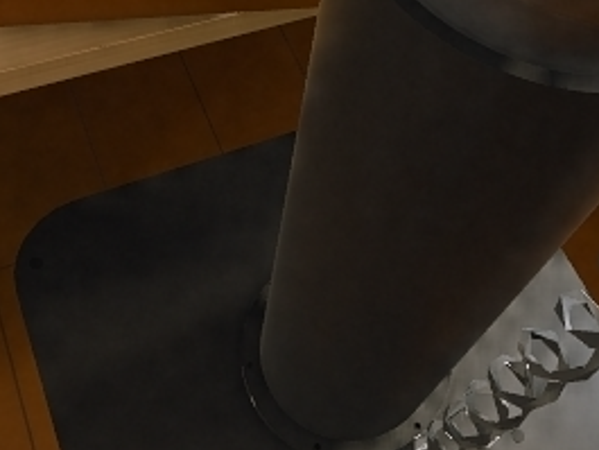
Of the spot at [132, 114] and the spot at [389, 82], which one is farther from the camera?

the spot at [132, 114]

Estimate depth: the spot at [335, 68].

0.337 meters

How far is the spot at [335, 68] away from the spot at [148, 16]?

0.225 meters

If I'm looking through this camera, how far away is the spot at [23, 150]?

1.316 meters

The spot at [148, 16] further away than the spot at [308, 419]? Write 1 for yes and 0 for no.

0

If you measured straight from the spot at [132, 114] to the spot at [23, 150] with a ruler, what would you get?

0.175 meters

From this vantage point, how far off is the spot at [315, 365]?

0.606 meters

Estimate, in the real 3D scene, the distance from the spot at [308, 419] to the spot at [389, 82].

0.483 meters

